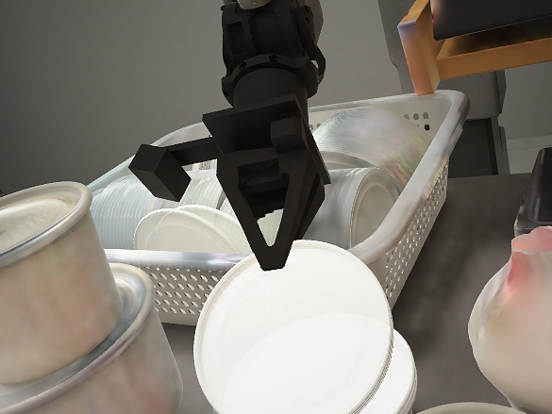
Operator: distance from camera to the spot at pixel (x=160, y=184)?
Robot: 17.4 inches.
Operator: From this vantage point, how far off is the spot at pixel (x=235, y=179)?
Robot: 15.6 inches.
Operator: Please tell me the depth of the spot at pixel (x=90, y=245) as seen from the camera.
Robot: 13.3 inches.
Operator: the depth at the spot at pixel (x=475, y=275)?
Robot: 21.5 inches.
